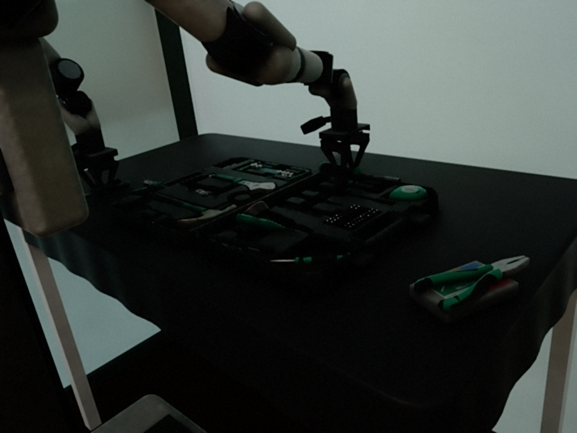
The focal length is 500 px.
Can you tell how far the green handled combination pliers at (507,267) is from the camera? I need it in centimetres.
62.6 centimeters

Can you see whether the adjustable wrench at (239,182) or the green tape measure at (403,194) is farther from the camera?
the adjustable wrench

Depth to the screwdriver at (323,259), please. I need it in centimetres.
70.6 centimeters

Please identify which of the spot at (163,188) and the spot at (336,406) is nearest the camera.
the spot at (336,406)

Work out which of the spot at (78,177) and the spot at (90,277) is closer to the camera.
the spot at (78,177)

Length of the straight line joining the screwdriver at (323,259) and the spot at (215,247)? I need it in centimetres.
17.8 centimeters

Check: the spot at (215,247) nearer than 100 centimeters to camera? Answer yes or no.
yes

